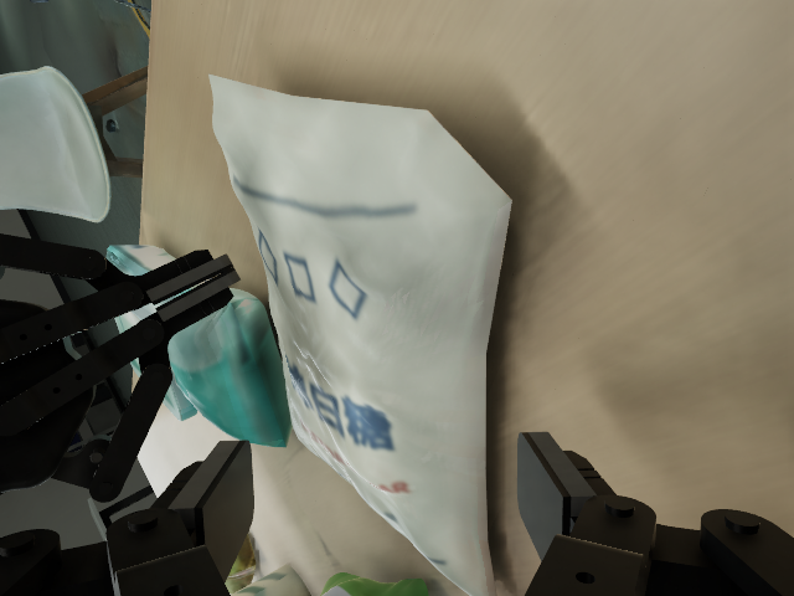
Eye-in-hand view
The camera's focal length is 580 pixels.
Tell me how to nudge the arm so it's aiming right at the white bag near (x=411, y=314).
0.7 centimetres to the right, 3.6 centimetres up
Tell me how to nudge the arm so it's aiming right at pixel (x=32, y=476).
13.8 centimetres to the left, 3.6 centimetres down
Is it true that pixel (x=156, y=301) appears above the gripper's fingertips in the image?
yes
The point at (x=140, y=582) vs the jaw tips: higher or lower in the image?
lower
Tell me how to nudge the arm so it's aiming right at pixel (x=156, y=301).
9.7 centimetres to the left, 2.9 centimetres up
